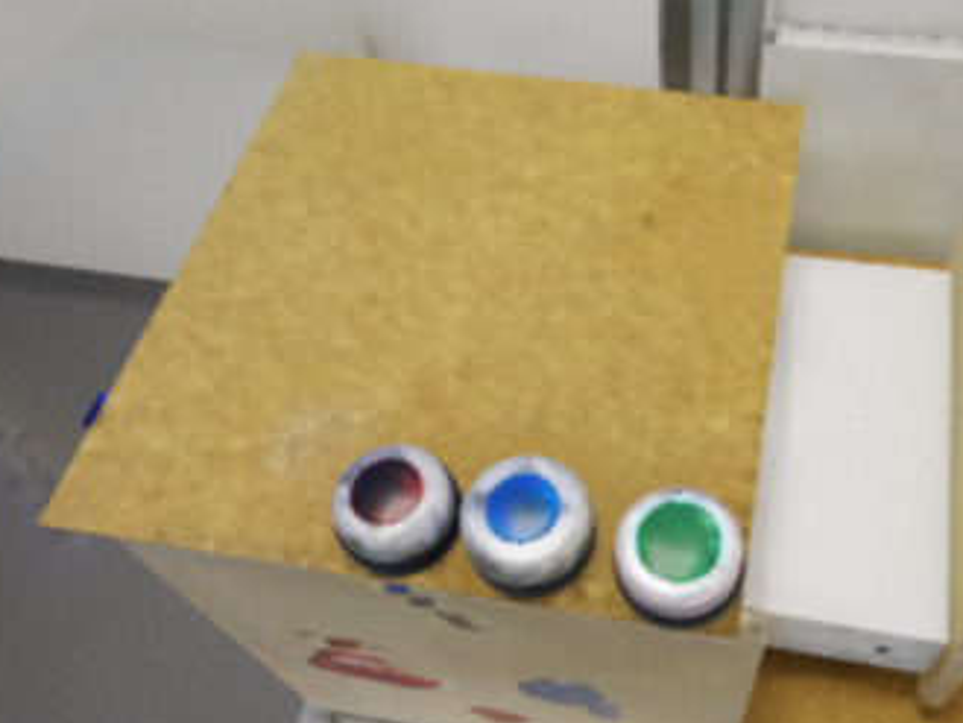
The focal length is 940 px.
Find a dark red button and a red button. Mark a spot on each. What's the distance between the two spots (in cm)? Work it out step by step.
Dark red button: pixel (390, 496), depth ≈ 50.0 cm
Red button: pixel (420, 540), depth ≈ 49.6 cm
Gap in the image plane ≈ 2.8 cm
Depth gap = 50.0 − 49.6 = 0.4 cm
Total distance = √(gap in the image plane² + depth gap²) = √(2.8² + 0.4²) = 2.8 cm
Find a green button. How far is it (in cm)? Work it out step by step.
Position in the image: (718, 598)
Opposite edges: (679, 485), (679, 629)
Size in the image = 629 − 485 = 144 px
Real size ≈ 7.3 cm
Depth = focal length × real size / size in the image = 940 × 7.3 / 144 = 47.7 cm
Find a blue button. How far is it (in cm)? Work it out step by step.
Position in the image: (522, 569)
Opposite edges: (496, 462), (561, 590)
Size in the image = √((561 − 496)² + (590 − 462)²) = 144 px
Real size ≈ 7.6 cm
Depth = focal length × real size / size in the image = 940 × 7.6 / 144 = 49.6 cm
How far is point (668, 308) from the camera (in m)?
0.605
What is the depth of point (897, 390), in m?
0.694
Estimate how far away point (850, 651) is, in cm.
63.9
